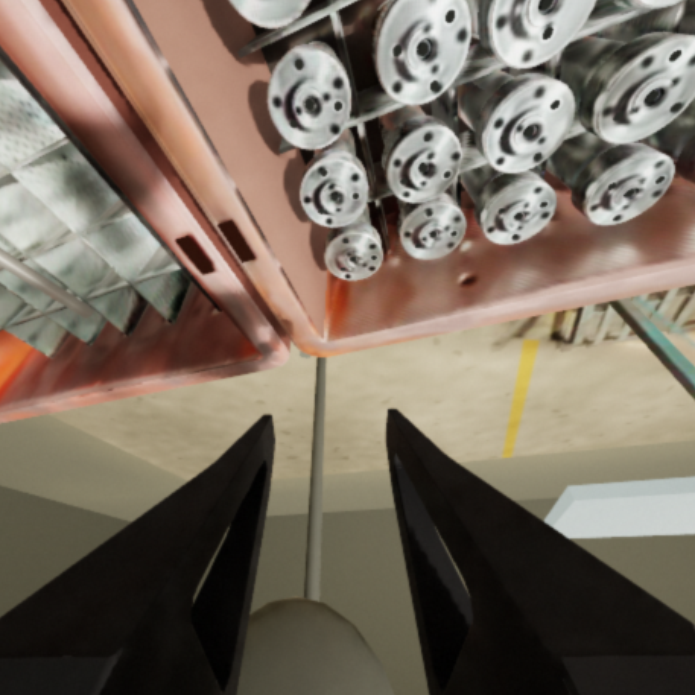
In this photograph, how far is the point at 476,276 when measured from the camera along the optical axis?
18.6 cm

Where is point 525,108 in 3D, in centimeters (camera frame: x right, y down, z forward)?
(7.4, -10.2, 12.6)

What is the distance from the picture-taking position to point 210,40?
0.111 meters

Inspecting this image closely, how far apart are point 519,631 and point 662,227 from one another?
0.217m

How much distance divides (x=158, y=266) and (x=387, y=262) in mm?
172

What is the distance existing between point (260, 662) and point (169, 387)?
847mm

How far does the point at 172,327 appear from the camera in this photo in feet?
0.828

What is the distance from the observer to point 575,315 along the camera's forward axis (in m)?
1.510

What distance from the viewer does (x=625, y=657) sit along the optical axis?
37 millimetres

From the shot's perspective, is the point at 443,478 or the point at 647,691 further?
the point at 443,478

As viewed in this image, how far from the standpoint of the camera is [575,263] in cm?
17.2

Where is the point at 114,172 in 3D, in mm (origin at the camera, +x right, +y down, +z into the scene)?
(-90, -69, 108)

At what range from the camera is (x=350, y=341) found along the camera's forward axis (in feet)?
0.620

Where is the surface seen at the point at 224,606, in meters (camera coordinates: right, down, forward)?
(-0.031, 0.063, 0.081)

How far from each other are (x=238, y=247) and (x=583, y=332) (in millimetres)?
1944

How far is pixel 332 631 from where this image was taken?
2.494 feet

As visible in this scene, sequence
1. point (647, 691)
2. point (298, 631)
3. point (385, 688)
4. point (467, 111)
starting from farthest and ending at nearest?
point (298, 631)
point (385, 688)
point (467, 111)
point (647, 691)

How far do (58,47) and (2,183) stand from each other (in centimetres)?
18.2

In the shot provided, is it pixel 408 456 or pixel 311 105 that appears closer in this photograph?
pixel 408 456

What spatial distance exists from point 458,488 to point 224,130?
0.462 ft

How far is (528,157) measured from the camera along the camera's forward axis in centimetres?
14.2

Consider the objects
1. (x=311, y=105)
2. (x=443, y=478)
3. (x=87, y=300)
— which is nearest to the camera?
(x=443, y=478)

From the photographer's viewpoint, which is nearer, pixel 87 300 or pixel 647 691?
pixel 647 691
